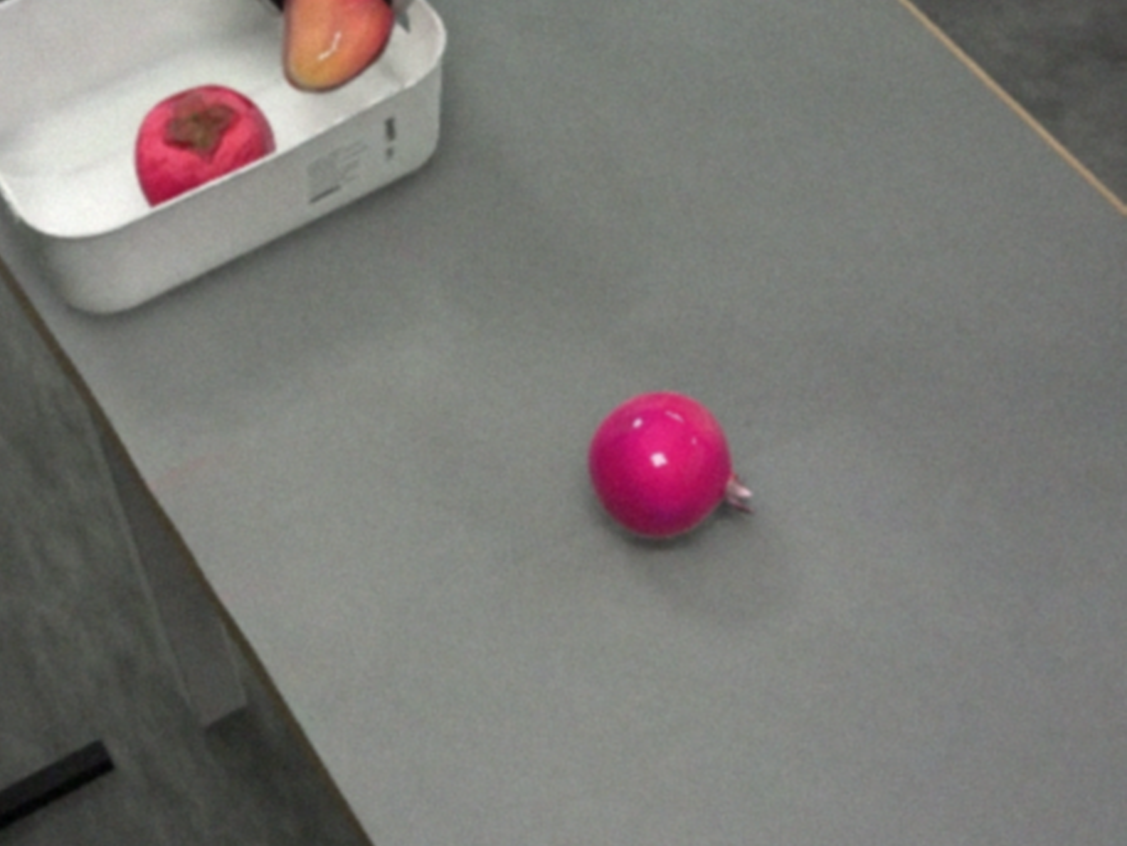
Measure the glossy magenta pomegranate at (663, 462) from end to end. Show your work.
Actual size ~ 7.7 cm
Edges: (644, 395), (683, 532)
Size in pixels = sqrt((683 - 644)**2 + (532 - 395)**2) = 142 px
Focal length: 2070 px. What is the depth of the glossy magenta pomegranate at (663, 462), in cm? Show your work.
Distance = focal length * actual size / size in pixels = 2070 * 7.7 / 142 = 112.2 cm
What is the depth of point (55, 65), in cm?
133.2
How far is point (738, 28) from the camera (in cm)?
137.7
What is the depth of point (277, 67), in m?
1.372
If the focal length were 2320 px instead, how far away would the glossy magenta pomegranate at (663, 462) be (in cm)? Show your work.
Distance = focal length * actual size / size in pixels = 2320 * 7.7 / 142 = 125.8 cm
